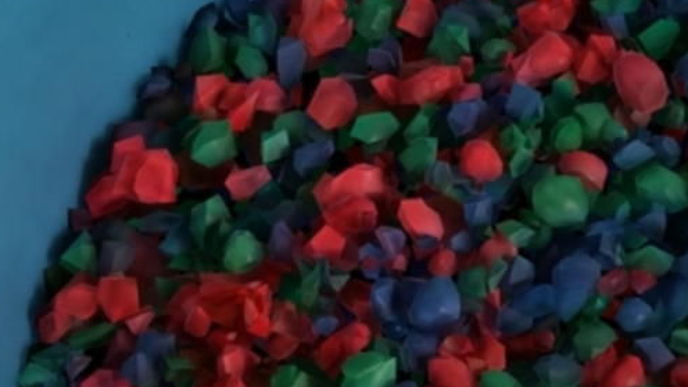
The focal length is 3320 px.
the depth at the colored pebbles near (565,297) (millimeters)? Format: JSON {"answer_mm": 409}
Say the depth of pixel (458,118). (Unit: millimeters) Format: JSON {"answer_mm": 421}
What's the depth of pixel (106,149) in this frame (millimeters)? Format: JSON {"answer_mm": 444}
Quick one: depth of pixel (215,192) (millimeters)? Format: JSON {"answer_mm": 437}
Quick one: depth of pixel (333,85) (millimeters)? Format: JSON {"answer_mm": 432}
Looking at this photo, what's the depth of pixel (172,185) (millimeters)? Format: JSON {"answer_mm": 432}
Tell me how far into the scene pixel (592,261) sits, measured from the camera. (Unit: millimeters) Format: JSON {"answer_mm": 410}
